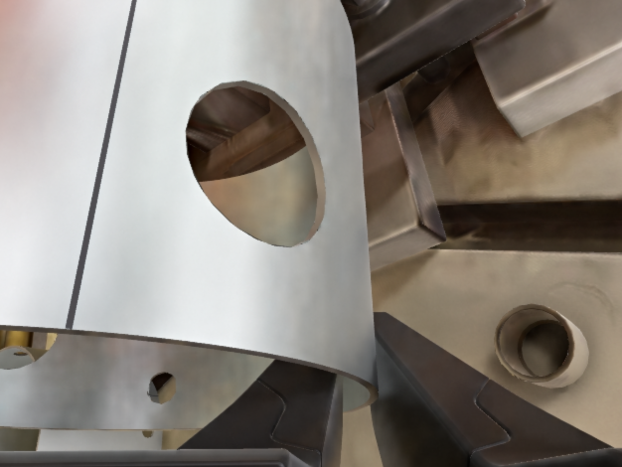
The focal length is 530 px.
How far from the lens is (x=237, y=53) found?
2.76 inches

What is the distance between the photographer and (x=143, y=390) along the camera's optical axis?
0.140 meters

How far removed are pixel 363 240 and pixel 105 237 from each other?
0.149 ft

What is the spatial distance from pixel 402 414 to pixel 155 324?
4.2cm

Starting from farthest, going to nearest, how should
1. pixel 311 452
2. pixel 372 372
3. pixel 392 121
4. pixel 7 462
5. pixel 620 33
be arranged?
pixel 392 121 > pixel 620 33 > pixel 372 372 > pixel 311 452 > pixel 7 462

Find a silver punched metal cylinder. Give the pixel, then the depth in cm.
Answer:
(16, 150), 5.3 cm

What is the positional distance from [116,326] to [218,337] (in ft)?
0.033

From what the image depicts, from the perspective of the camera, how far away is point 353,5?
21.2cm

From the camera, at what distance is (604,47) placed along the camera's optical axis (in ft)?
0.619

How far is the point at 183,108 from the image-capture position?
0.062 m

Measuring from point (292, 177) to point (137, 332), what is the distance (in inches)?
4.07

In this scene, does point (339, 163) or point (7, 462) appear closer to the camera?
point (7, 462)

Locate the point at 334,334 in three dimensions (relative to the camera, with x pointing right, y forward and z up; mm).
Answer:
(3, 68, -13)

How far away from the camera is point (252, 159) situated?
0.262 m

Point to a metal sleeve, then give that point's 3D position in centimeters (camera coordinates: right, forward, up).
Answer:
(516, 333), at (7.6, 20.0, -3.7)

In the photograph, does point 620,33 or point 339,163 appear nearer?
point 339,163

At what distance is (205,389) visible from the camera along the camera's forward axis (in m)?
0.139

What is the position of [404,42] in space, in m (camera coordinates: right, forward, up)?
(0.036, 0.201, 0.074)

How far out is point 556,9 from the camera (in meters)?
0.204
